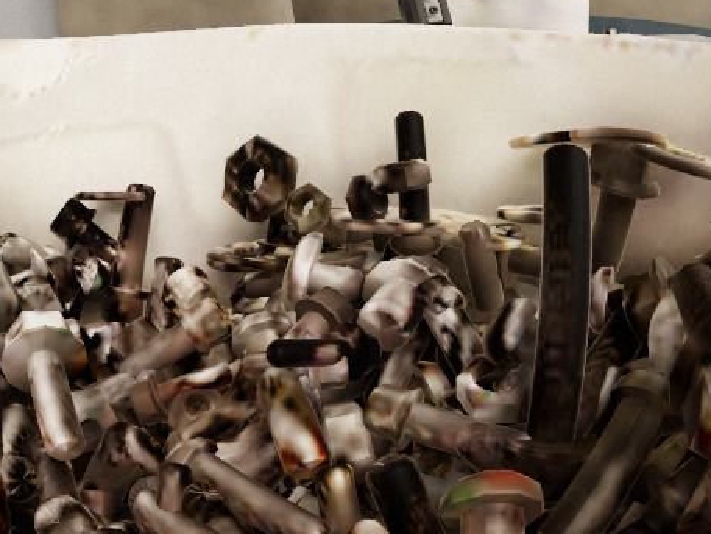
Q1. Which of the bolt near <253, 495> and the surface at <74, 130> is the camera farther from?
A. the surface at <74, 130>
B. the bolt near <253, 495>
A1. A

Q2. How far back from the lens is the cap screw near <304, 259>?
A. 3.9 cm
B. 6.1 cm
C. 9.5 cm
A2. B

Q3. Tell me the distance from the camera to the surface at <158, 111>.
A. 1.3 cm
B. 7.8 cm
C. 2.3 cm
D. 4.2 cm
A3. B

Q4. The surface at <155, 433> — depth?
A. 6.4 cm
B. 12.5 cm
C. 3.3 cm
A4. A

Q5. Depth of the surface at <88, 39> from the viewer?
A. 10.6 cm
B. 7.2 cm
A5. B

